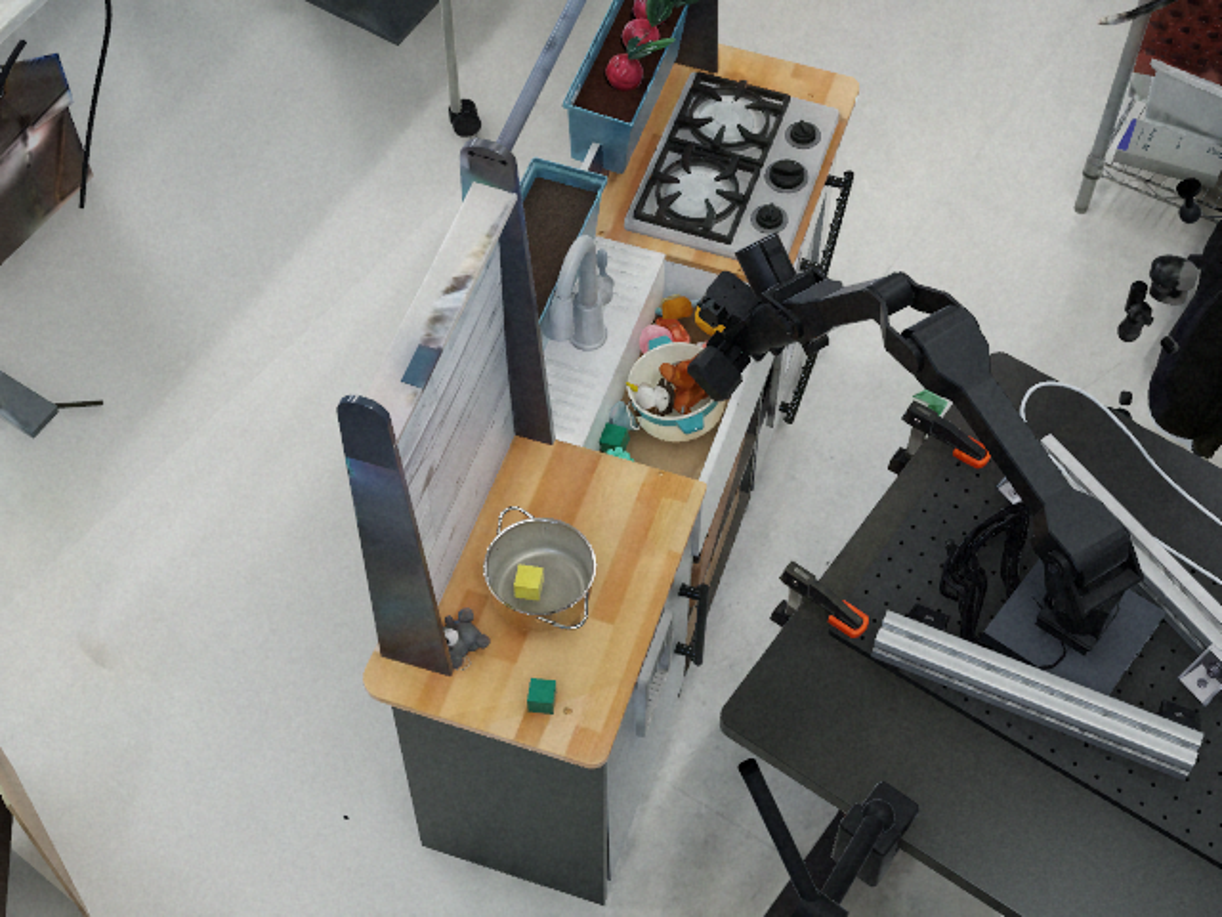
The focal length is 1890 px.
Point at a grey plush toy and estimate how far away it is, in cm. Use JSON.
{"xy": [464, 631], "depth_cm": 216.0}
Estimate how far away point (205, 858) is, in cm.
264.6
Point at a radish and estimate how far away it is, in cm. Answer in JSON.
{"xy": [625, 65], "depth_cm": 244.9}
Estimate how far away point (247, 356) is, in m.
3.12
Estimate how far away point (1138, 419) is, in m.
3.04
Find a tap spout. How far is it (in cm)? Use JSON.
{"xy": [564, 321], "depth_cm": 224.4}
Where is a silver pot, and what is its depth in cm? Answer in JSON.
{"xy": [564, 554], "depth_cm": 224.2}
